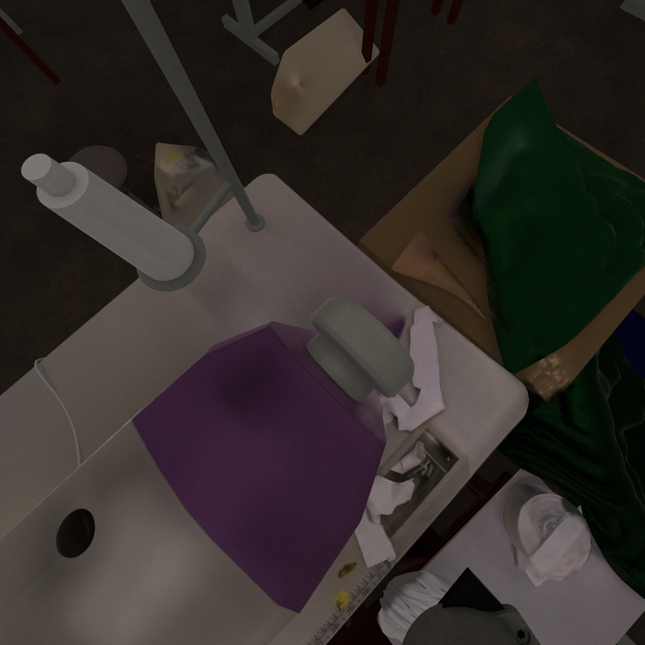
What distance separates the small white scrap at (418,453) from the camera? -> 312 millimetres
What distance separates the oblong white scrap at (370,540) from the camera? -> 289 millimetres
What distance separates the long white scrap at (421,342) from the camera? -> 332 millimetres
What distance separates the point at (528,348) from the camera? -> 366 millimetres
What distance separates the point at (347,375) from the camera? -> 132 millimetres
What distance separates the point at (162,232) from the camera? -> 227 millimetres
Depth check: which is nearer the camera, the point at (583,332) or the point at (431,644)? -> The point at (431,644)
